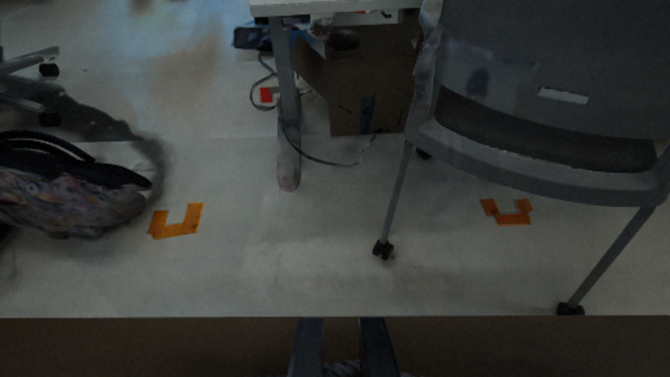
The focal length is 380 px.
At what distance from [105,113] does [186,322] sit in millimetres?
1721

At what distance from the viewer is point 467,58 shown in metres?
0.688

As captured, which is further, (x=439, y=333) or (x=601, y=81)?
(x=601, y=81)

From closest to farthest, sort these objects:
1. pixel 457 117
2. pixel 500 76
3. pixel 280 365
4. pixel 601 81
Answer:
1. pixel 280 365
2. pixel 601 81
3. pixel 500 76
4. pixel 457 117

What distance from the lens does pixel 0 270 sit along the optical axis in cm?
111.8

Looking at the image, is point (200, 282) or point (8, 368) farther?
point (200, 282)

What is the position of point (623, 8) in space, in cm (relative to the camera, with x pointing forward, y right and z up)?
(47.7, 35.8, 22.3)

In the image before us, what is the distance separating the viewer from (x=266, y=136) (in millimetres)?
1493

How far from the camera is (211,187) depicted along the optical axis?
4.339ft

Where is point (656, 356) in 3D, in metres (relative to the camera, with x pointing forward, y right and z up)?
(0.154, 0.129, -0.067)

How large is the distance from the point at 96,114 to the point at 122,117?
11.6 centimetres

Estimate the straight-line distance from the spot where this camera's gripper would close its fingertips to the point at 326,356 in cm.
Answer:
4.6

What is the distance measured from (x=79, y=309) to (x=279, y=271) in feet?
1.780

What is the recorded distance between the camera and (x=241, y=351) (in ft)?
0.518

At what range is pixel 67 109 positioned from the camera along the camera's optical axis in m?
1.612

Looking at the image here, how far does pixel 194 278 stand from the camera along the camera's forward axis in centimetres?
109.9

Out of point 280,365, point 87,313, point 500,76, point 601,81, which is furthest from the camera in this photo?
point 87,313

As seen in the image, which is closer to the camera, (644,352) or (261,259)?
(644,352)

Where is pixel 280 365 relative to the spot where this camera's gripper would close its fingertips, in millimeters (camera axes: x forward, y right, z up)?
(39, -24, -23)

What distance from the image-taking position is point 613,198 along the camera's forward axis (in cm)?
71.1

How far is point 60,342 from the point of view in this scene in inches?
6.35

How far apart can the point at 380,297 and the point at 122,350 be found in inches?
37.49

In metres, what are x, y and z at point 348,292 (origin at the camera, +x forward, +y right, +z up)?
(1.068, 0.038, -0.289)

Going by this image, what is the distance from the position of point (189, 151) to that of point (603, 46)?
1.294m

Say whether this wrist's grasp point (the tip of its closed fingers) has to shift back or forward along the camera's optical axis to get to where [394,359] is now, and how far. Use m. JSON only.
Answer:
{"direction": "back", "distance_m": 0.025}

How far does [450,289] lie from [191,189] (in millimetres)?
896

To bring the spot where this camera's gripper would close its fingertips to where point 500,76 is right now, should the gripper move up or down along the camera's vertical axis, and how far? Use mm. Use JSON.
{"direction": "up", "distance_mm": 242}
